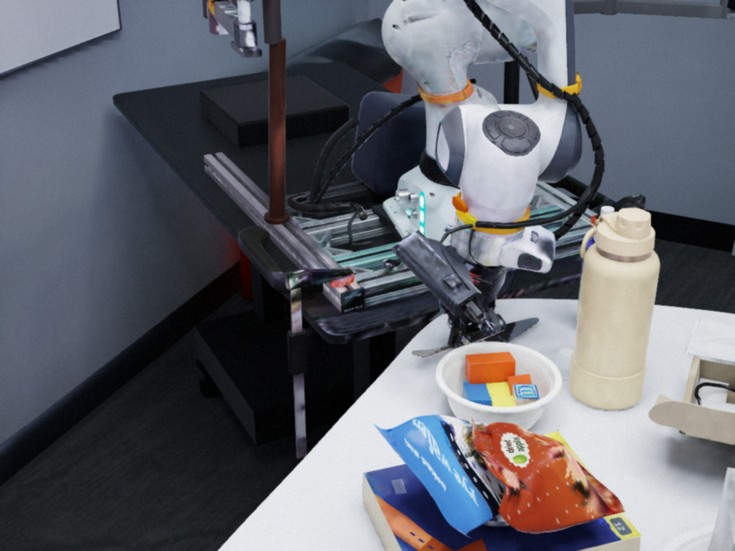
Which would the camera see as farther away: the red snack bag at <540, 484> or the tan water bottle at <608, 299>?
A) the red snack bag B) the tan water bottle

B

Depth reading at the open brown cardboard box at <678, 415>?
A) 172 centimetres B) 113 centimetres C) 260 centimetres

B

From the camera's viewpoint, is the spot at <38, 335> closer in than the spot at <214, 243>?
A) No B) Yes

B

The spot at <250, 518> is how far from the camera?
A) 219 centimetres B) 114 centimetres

B

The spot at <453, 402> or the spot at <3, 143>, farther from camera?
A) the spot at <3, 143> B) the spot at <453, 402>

A

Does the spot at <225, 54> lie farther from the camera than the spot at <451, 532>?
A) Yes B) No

A

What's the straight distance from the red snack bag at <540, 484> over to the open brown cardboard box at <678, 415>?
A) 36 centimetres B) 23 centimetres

B

